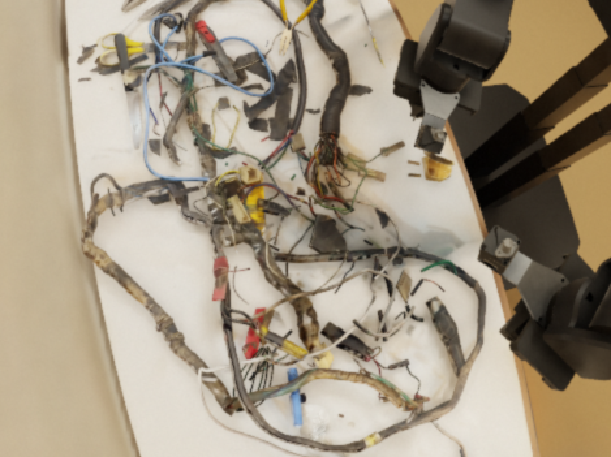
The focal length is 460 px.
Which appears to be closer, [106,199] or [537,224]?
[106,199]

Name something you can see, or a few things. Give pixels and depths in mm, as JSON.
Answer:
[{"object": "wiring harness branch", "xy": [417, 406], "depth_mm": 517}]

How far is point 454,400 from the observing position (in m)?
0.523

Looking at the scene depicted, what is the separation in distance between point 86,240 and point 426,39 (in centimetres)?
45.5

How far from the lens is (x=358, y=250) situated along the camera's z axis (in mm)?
577

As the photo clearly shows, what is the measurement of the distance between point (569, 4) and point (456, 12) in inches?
79.37

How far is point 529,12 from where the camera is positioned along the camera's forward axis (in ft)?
5.708

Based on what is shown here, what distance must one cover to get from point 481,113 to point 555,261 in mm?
488

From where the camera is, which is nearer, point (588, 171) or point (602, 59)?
point (602, 59)

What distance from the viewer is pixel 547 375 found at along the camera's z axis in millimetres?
323

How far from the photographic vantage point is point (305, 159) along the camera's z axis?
0.600 meters

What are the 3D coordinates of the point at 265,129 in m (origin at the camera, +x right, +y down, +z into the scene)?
(-0.054, -0.134, 0.611)

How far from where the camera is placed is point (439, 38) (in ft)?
1.350

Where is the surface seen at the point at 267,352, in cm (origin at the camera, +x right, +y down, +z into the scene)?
(-4.5, 14.8, 53.6)

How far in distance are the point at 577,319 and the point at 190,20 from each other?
617mm

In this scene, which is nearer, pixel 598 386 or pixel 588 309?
pixel 588 309

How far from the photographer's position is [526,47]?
1.687 meters

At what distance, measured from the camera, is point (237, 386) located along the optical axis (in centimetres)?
48.9
